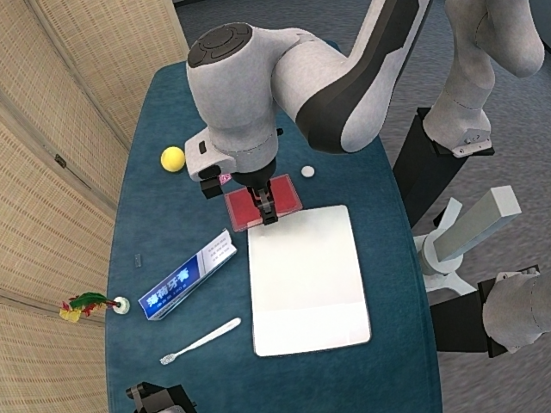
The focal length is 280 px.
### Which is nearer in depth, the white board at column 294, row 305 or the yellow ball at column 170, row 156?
The white board.

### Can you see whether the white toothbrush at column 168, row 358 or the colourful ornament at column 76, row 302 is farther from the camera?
The white toothbrush.

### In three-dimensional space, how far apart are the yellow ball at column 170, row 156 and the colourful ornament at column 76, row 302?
39.5 centimetres.

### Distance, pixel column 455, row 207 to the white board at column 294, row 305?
100.7 centimetres.

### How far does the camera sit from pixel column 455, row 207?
109.3 centimetres.

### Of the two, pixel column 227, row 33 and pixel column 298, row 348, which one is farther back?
Pixel column 298, row 348.

